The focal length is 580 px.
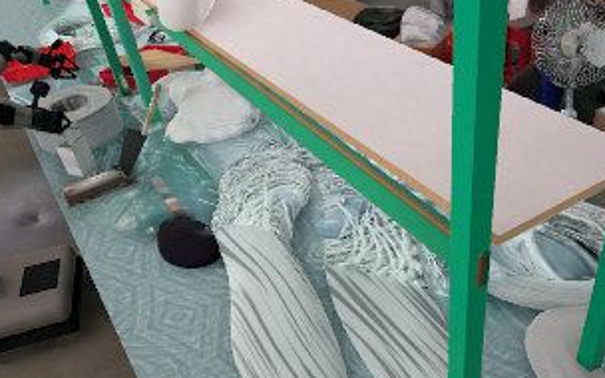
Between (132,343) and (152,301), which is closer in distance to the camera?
(132,343)

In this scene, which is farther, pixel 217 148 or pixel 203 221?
pixel 217 148

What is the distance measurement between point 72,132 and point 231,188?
0.65m

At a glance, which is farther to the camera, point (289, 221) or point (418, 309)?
point (289, 221)

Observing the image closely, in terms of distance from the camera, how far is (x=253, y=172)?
187.0 cm

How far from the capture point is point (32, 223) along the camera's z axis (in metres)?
3.33

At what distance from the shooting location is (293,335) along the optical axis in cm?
126.0

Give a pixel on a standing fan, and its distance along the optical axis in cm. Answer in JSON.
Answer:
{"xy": [550, 58], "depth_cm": 236.5}

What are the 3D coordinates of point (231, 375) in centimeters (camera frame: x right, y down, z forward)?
(-15.9, 41.5, 126.8)

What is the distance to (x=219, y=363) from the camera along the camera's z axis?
1303 millimetres

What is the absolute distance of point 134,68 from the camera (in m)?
2.29

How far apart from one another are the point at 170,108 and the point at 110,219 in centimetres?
71.0

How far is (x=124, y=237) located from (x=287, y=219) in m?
0.50

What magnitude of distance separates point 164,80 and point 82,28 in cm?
128.3

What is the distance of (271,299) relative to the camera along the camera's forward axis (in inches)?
53.11

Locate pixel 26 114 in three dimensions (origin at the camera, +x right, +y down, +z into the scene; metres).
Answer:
(-0.772, -0.199, 1.770)

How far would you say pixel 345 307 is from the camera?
136.9 centimetres

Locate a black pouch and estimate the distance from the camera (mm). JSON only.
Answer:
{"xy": [180, 235], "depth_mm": 1682}

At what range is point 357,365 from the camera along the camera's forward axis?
1232 mm
